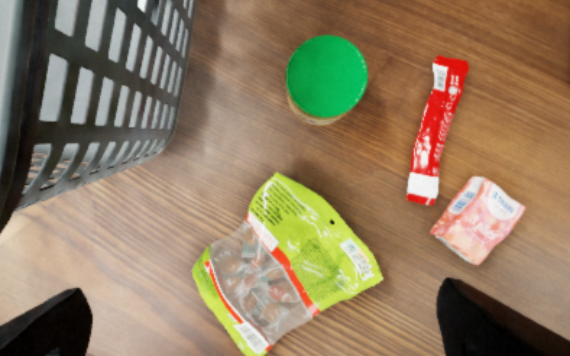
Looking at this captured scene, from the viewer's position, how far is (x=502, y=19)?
0.356 metres

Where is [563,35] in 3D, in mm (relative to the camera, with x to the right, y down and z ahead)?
(274, -141, 356)

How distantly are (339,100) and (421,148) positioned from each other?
0.123m

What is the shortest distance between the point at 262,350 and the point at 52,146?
304 mm

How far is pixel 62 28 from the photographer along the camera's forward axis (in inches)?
13.48

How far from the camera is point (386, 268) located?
0.379m

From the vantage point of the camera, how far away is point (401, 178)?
0.371 metres

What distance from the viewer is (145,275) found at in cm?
38.6

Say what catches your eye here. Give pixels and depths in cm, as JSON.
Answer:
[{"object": "pink tissue pack", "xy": [481, 222], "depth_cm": 34.6}, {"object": "grey plastic basket", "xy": [61, 49], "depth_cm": 13.7}]

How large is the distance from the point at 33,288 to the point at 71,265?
0.051m

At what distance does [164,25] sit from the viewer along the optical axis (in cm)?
34.0

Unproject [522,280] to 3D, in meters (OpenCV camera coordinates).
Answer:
(0.239, 0.101, 0.376)

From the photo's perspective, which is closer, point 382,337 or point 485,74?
point 485,74

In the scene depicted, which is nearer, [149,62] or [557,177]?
[149,62]

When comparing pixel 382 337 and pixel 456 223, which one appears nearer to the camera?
pixel 456 223

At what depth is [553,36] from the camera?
0.357 metres

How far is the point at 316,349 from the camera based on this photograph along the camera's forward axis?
1.272 ft

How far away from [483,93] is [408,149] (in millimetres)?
93
